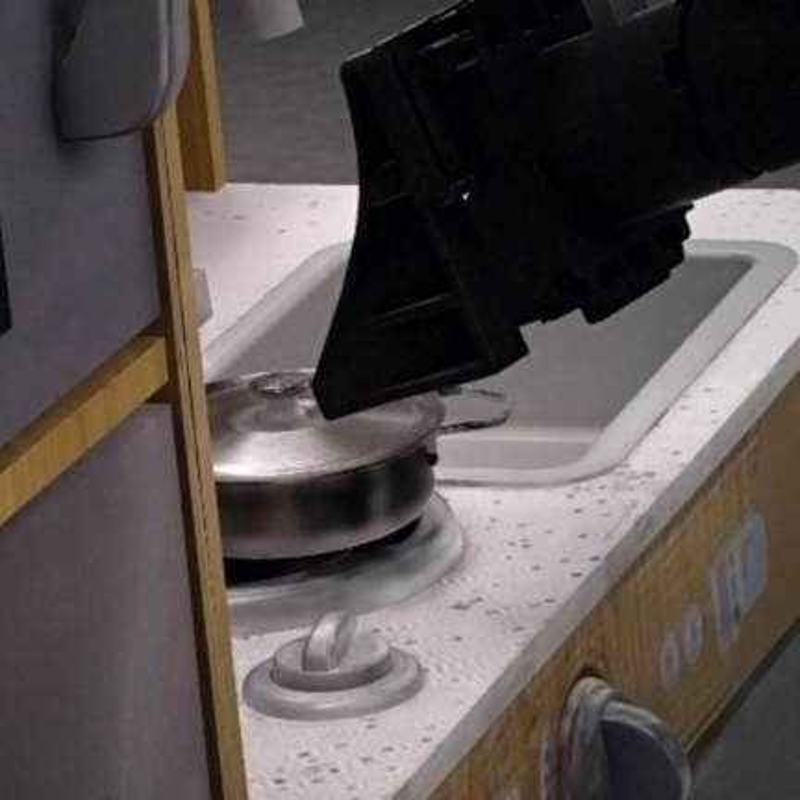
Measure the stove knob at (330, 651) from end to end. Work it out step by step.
True span: about 3.5 cm
Edge pixels: (272, 662), (388, 642)
Span in pixels = sqrt((388 - 272)^2 + (662 - 642)^2) = 118 px
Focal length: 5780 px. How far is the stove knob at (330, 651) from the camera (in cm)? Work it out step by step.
Distance from the camera = focal length * true span / span in pixels = 5780 * 3.5 / 118 = 171.4 cm
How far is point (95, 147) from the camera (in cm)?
142.7
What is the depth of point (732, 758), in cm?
192.5
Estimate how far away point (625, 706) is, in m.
1.77
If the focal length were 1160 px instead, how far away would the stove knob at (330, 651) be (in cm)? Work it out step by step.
Distance from the camera = focal length * true span / span in pixels = 1160 * 3.5 / 118 = 34.4 cm
